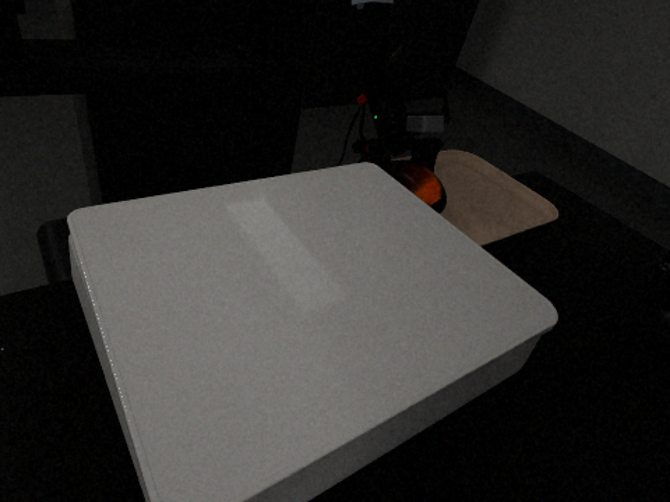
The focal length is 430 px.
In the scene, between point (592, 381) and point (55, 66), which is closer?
point (592, 381)

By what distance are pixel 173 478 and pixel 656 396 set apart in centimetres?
52.6

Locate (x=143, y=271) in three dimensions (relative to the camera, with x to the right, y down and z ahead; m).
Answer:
(-0.158, 0.017, 0.350)

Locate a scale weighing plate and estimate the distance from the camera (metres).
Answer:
(233, 352), 0.309 metres

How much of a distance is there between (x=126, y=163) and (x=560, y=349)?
94.5 cm

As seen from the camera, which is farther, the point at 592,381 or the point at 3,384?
the point at 592,381

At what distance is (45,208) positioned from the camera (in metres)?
1.872

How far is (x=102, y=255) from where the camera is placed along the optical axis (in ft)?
1.161

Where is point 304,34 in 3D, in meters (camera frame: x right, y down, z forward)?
(-0.074, -0.527, 1.053)

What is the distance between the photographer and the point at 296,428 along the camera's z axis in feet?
0.903

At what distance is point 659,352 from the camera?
54.7cm

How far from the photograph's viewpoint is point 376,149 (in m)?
0.666

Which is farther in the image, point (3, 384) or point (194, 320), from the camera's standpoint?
point (3, 384)

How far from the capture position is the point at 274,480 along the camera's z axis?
248mm

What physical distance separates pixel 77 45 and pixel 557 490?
1.003 m

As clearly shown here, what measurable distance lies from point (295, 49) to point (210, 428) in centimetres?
100.3

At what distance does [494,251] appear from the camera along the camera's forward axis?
2.187ft

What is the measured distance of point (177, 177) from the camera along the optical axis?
1.096 meters
